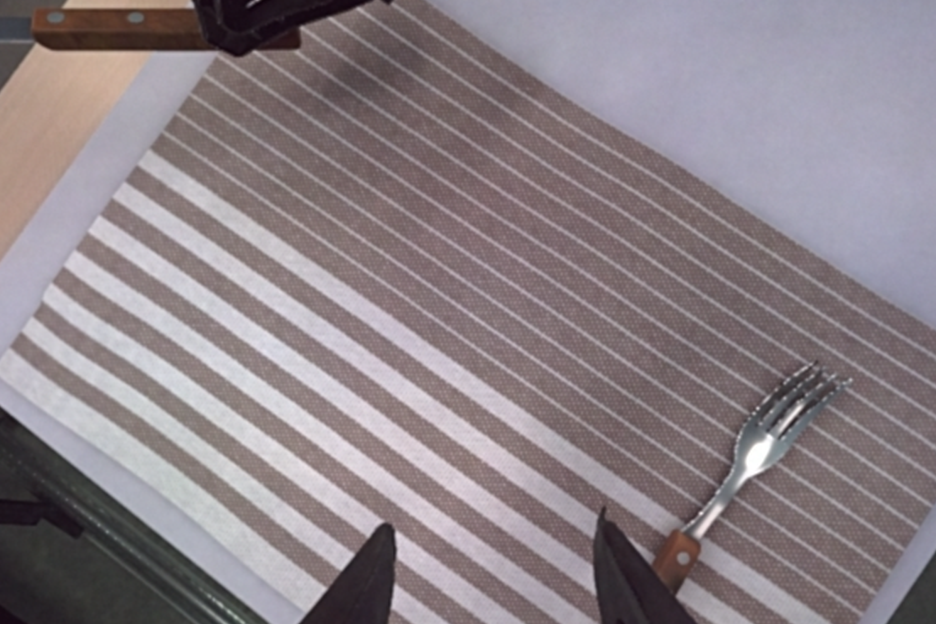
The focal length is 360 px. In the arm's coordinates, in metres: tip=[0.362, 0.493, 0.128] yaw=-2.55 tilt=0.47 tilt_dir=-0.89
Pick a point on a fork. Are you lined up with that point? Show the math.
Fork: at (757, 442)
Going straight down, the gripper lands at: (503, 443)
Offset right in the image ≈ 0.127 m
Offset up in the image ≈ 0.006 m
Image right, in the arm's axes = (cos(yaw), sin(yaw)) = (cos(-2.55), sin(-2.55)) = (-0.830, -0.558)
Image up, in the arm's axes = (-sin(yaw), cos(yaw)) = (0.558, -0.830)
Move = offset right × image right + offset up × image up = 0.127 × (-0.830, -0.558) + 0.006 × (0.558, -0.830) = (-0.102, -0.076) m
Target = tip + move = (0.362, 0.493) + (-0.102, -0.076) = (0.260, 0.417) m
Length of the move = √((-0.102)² + (-0.076)²) = 0.127 m
Lined up (within 0.02 m)? 0.127 ≥ 0.02, so no
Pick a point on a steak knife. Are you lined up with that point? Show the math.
Steak knife: at (110, 26)
Going straight down, the gripper lands at: (503, 443)
Offset right in the image ≈ -0.161 m
Offset up in the image ≈ 0.174 m
Image right, in the arm's axes = (cos(yaw), sin(yaw)) = (cos(-2.55), sin(-2.55)) = (-0.830, -0.558)
Image up, in the arm's axes = (-sin(yaw), cos(yaw)) = (0.558, -0.830)
Move = offset right × image right + offset up × image up = -0.161 × (-0.830, -0.558) + 0.174 × (0.558, -0.830) = (0.231, -0.055) m
Target = tip + move = (0.362, 0.493) + (0.231, -0.055) = (0.593, 0.438) m
Length of the move = √(0.231² + (-0.055)²) = 0.237 m
Lined up (within 0.02 m)? 0.237 ≥ 0.02, so no
